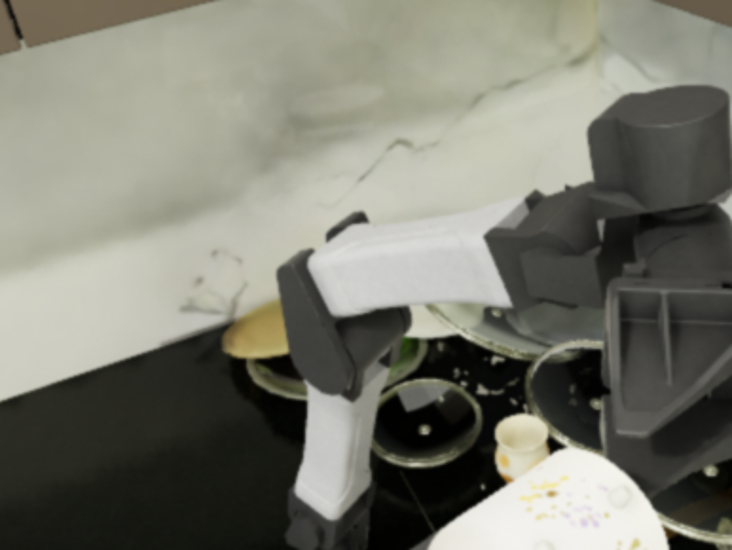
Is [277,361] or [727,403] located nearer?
[727,403]

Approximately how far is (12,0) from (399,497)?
0.68 metres

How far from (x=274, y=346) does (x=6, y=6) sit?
0.62 metres

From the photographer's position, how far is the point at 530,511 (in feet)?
1.05

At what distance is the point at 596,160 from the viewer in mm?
496

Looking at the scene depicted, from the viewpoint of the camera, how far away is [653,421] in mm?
360

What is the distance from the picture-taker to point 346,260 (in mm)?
668

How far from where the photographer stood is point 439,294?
0.63m

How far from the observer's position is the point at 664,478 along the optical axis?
38.3cm

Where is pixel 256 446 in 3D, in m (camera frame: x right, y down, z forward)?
(-0.145, 0.229, 1.199)

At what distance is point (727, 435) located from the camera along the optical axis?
0.41m

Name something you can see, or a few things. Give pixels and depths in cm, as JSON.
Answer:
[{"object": "small glass lid", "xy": [404, 433], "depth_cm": 113.2}, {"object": "white cup", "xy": [588, 533], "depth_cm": 31.5}]

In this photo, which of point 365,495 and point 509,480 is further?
point 509,480

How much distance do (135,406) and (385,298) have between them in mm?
756

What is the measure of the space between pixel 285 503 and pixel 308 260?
20.00 inches

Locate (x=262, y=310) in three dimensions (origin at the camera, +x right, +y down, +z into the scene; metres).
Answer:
(-0.165, 0.057, 1.444)

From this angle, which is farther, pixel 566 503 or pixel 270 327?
pixel 270 327

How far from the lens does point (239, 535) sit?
1.07 m
